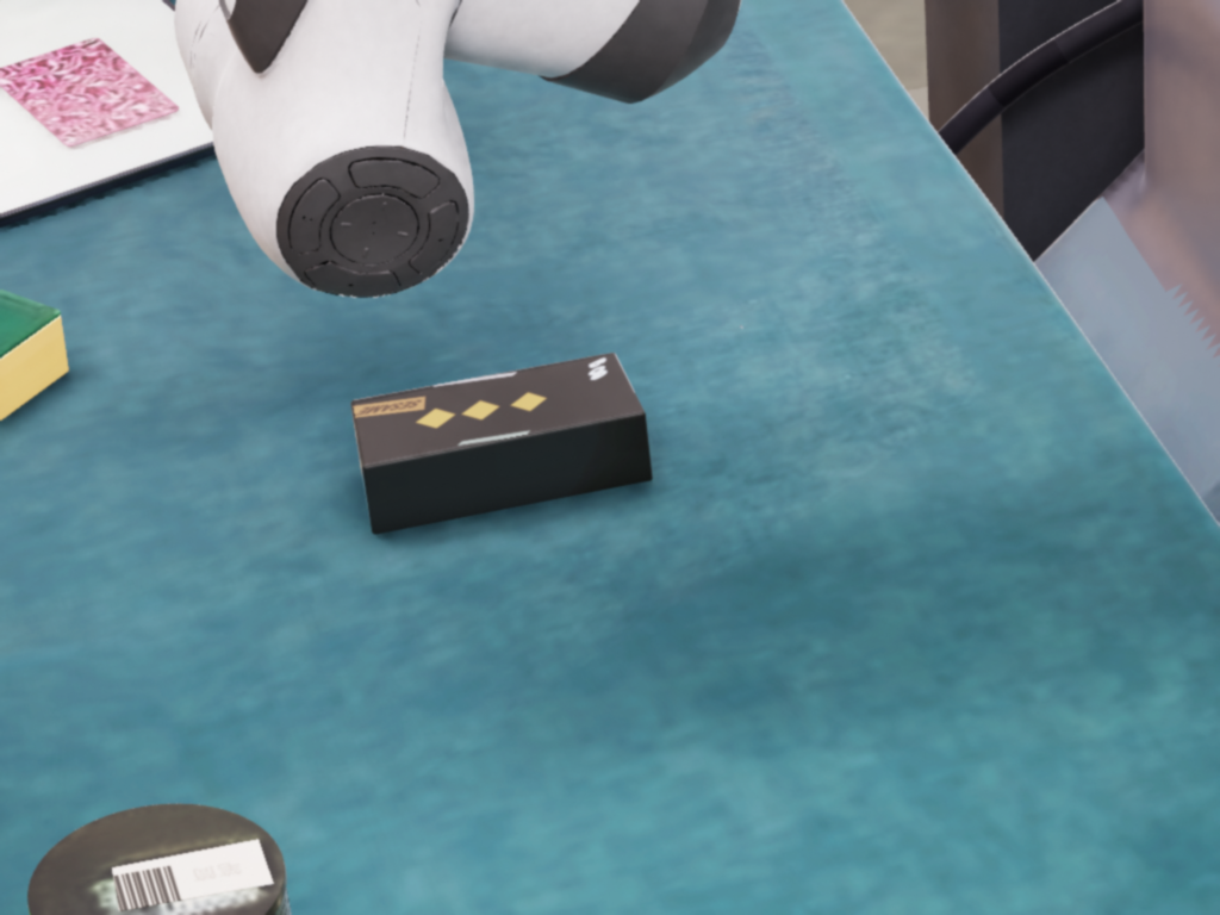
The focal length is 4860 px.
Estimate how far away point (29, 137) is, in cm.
217.5
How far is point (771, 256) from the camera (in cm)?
205.6
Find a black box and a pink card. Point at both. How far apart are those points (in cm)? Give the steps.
Black box: pixel (410, 472), depth ≈ 188.2 cm
Pink card: pixel (67, 82), depth ≈ 221.2 cm
Difference across the image ≈ 24.5 cm
Depth difference = 221.2 − 188.2 = 33.0 cm
Total distance = √(difference across the image² + depth difference²) = √(24.5² + 33.0²) = 41.1 cm
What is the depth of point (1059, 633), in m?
1.811
